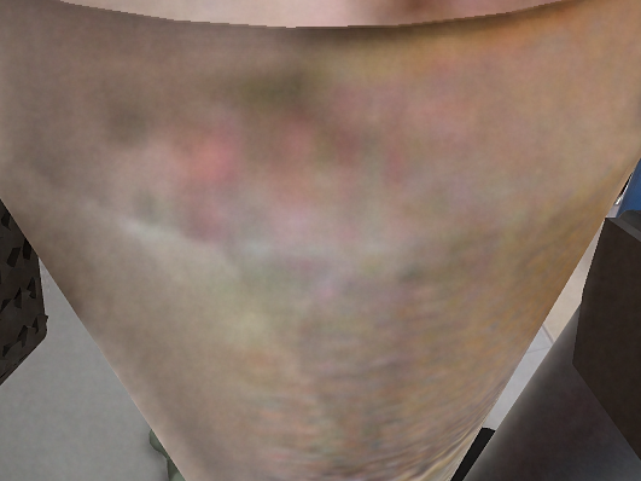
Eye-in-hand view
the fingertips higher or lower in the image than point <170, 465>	Higher.
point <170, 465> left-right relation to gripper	Left.
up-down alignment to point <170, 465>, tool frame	18.7 cm down.
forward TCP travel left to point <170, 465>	17.6 cm.
